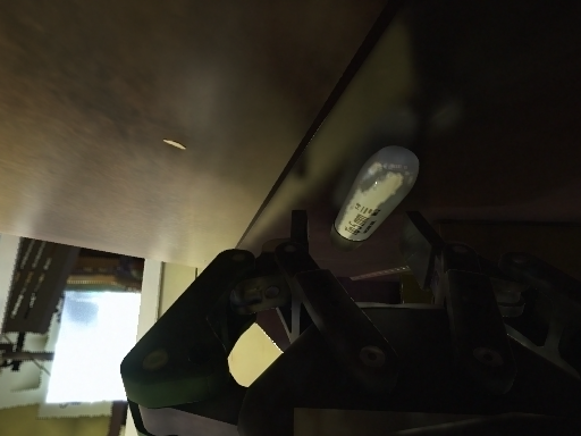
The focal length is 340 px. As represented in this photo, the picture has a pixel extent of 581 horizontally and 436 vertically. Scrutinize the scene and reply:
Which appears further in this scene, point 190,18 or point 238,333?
point 238,333

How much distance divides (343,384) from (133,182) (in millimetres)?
156

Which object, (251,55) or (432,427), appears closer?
(432,427)

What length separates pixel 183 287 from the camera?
0.937 m

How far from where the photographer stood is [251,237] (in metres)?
0.277

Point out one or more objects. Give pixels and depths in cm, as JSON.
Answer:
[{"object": "marker", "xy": [390, 167], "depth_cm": 11.1}]

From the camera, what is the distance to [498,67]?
80 millimetres

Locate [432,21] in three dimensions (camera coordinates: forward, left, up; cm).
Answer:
(6.8, -2.8, 3.9)

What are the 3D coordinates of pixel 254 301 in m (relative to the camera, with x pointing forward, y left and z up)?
(0.124, 0.013, -0.030)

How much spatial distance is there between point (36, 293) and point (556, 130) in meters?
1.025

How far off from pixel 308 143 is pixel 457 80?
0.162 ft

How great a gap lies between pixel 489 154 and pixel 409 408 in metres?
0.095

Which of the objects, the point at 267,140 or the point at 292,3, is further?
the point at 267,140

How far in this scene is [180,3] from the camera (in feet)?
0.232

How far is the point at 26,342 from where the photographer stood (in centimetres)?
80.1

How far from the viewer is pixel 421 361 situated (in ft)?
0.267

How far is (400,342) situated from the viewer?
0.087m

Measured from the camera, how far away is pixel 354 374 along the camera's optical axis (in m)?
0.072
